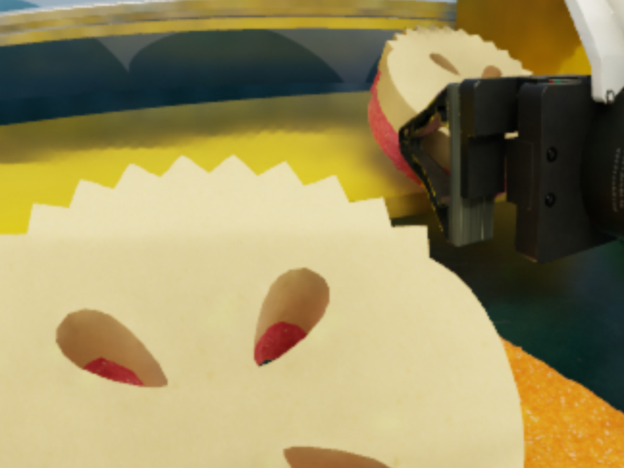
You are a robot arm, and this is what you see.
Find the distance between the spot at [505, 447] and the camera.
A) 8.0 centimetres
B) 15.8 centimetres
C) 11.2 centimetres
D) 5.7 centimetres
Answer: A) 8.0 centimetres
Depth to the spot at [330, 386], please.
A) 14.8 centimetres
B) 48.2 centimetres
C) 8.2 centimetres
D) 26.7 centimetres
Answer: C) 8.2 centimetres
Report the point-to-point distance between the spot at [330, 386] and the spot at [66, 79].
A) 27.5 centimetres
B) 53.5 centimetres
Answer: B) 53.5 centimetres
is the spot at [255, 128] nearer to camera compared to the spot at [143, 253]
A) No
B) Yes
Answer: A) No
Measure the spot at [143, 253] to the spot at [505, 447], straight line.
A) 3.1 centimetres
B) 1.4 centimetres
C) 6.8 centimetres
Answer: C) 6.8 centimetres
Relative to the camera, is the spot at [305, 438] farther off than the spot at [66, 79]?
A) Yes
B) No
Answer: B) No
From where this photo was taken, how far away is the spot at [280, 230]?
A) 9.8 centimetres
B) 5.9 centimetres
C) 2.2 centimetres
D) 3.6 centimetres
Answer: A) 9.8 centimetres
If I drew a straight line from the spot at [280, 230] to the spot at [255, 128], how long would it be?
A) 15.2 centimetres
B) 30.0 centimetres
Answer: B) 30.0 centimetres
